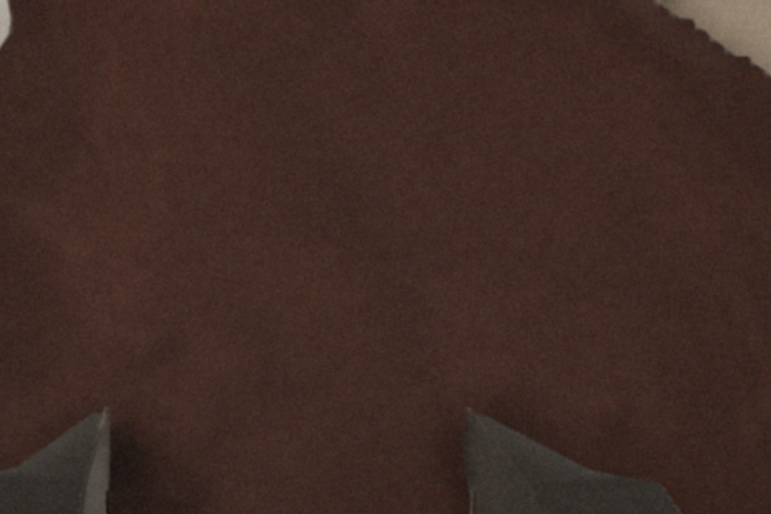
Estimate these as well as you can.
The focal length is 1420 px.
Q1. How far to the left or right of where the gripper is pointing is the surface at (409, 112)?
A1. 1.5 cm right

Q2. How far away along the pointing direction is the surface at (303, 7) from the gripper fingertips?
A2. 2.1 cm

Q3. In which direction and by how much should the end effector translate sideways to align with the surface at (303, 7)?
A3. 0.3 cm right

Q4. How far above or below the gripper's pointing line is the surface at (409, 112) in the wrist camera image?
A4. 3.3 cm up

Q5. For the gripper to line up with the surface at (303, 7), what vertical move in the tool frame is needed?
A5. 4.5 cm up

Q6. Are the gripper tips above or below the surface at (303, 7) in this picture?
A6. below

